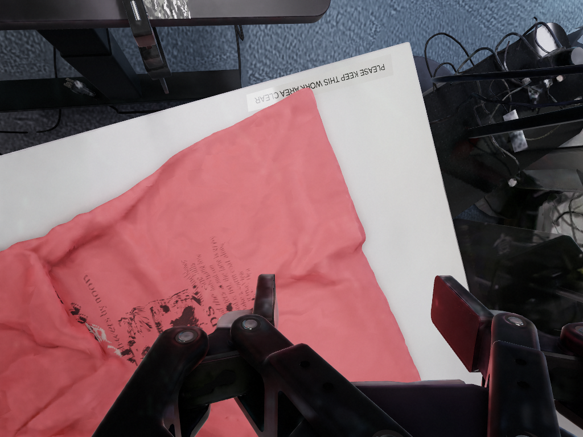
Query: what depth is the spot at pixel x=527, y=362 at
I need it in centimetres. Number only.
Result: 9.3
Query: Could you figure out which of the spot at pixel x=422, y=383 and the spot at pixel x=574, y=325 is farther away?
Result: spot at pixel x=574, y=325
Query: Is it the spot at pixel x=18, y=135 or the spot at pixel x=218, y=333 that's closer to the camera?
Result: spot at pixel x=218, y=333
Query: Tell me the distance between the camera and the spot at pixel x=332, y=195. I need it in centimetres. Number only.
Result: 45.2
